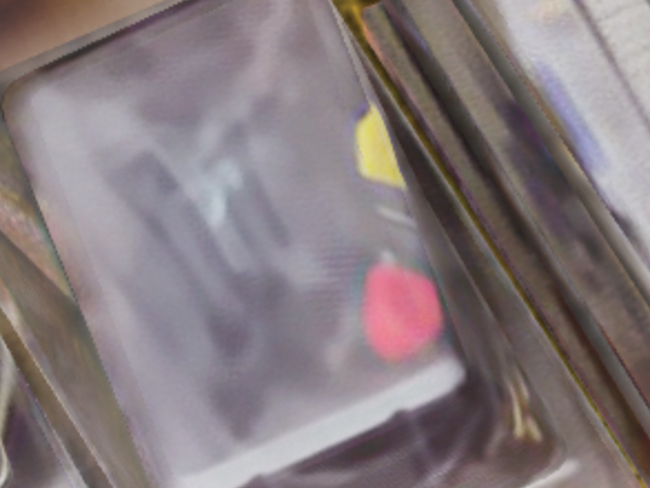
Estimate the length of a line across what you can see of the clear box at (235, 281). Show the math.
Real span ≈ 8.6 cm
Endpoints: (55, 394), (432, 158)
Apparent span = √((432 − 55)² + (394 − 158)²) = 445 px
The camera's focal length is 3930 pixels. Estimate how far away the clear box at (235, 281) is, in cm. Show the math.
Distance = focal length × real span / apparent span = 3930 × 8.6 / 445 = 76.0 cm
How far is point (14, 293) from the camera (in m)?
0.746
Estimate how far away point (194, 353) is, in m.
0.702
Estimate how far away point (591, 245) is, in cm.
73.0
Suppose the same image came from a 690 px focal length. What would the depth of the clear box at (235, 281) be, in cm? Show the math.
Distance = focal length × real span / apparent span = 690 × 8.6 / 445 = 13.3 cm
